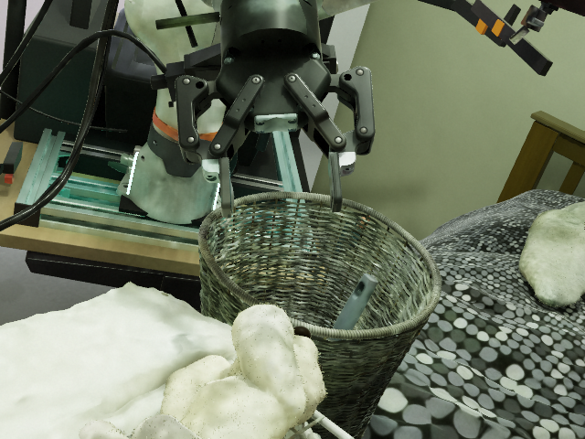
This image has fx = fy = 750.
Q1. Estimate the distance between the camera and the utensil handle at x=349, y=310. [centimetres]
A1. 90.1

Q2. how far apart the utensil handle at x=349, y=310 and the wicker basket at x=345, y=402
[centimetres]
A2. 11.9

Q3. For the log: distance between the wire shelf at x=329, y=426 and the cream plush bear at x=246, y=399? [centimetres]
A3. 12.0

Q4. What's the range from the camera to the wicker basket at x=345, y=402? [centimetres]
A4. 82.9

